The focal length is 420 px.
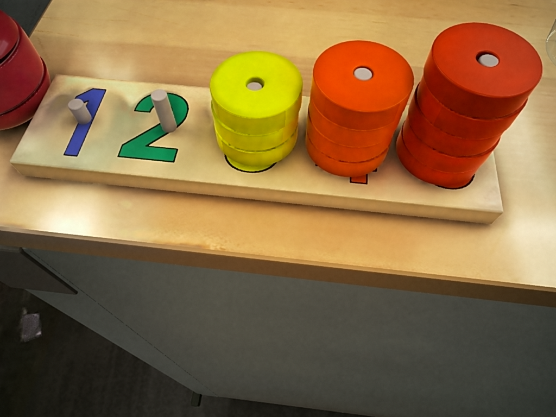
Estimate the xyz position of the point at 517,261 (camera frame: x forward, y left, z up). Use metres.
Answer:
(0.173, -0.100, -0.022)

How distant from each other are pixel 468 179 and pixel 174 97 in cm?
14.0

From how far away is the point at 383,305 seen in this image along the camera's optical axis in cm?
20.9

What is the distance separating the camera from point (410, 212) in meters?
0.180

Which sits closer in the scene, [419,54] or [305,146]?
[305,146]

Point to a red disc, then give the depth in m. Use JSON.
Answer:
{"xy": [496, 125], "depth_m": 0.144}

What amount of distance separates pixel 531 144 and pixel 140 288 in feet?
0.712

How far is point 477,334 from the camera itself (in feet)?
0.767

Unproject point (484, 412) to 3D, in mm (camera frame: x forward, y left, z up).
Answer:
(550, -273, -270)

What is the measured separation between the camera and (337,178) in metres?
0.180

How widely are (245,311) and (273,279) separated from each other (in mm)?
65

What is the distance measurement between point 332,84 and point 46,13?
0.203 metres

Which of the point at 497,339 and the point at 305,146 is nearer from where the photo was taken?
the point at 305,146

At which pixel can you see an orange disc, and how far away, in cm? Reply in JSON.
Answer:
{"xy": [340, 109], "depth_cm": 14.6}

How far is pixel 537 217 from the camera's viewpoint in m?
0.184

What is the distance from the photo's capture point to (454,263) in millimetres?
173

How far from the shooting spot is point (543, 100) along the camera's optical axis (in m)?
0.218

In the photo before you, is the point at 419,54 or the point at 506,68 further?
the point at 419,54

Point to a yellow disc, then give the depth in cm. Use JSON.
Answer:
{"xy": [250, 65], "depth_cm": 16.9}

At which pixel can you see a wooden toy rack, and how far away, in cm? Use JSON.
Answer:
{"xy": [141, 125], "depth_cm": 19.4}

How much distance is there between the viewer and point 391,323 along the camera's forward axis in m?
0.235
